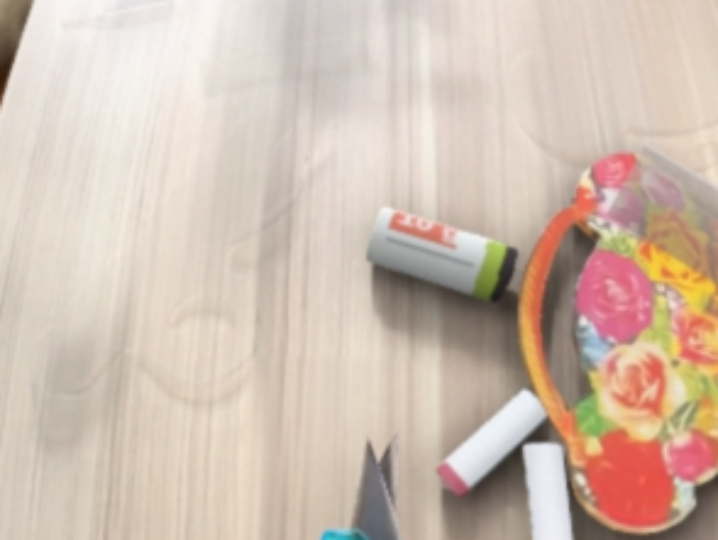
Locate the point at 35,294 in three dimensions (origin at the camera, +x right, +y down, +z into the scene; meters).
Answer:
(-0.096, 0.007, 0.217)

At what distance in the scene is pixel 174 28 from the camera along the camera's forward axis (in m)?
0.258

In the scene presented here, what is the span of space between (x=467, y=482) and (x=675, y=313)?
0.252 feet

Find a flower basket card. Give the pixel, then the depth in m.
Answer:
(707, 348), 0.201 m

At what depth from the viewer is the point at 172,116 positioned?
0.242m

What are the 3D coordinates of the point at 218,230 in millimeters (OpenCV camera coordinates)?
(-41, -12, 226)

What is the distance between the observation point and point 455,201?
0.230m

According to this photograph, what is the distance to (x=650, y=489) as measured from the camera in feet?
0.595

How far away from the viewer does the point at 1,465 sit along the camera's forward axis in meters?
0.196

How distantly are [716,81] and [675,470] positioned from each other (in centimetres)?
14.5

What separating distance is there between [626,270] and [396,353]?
0.070 meters

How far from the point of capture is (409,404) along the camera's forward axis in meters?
0.205

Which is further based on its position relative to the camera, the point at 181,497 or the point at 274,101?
the point at 274,101

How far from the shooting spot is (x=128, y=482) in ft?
0.642

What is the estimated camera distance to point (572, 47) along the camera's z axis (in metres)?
0.256

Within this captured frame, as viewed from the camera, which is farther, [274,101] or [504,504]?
[274,101]

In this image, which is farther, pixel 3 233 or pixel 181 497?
pixel 3 233

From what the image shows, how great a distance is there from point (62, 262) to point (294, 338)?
0.245 ft
